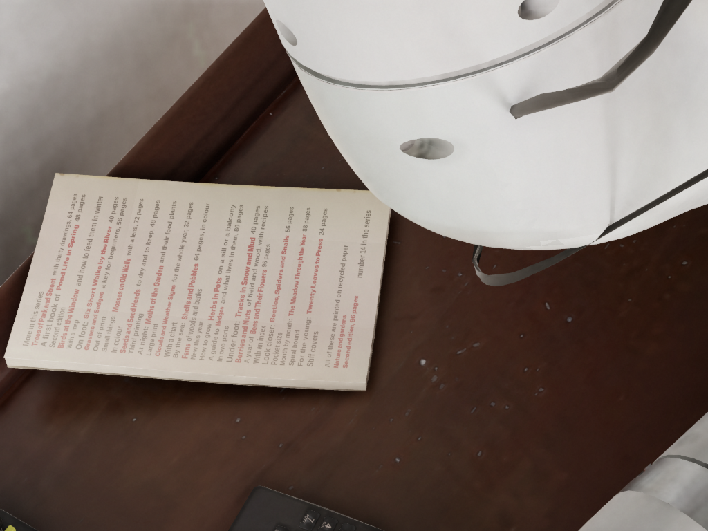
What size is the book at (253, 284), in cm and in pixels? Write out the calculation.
True size ~ 18.7 cm
Edge pixels: (29, 270), (380, 292)
Apparent size = sqrt((380 - 29)**2 + (292 - 270)**2) = 352 px
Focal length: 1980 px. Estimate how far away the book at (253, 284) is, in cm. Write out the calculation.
Distance from the camera = focal length * true size / apparent size = 1980 * 18.7 / 352 = 105.2 cm
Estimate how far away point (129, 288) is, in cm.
103.9
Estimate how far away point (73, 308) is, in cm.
103.3
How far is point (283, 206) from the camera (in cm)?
106.6
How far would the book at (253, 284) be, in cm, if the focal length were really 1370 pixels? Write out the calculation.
Distance from the camera = focal length * true size / apparent size = 1370 * 18.7 / 352 = 72.8 cm
